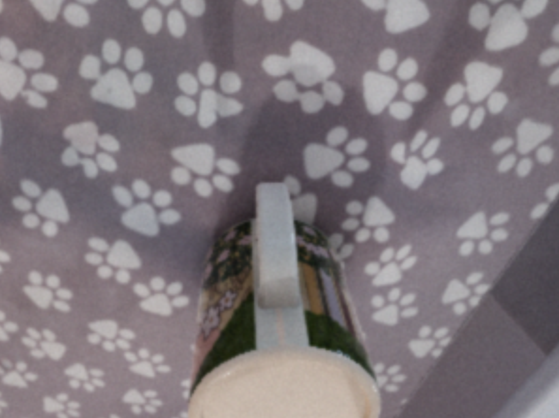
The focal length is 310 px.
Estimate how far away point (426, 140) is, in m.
0.161
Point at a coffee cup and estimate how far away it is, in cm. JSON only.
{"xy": [277, 392], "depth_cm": 11.0}
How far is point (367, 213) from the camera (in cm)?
17.2
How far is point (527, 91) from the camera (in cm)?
15.2
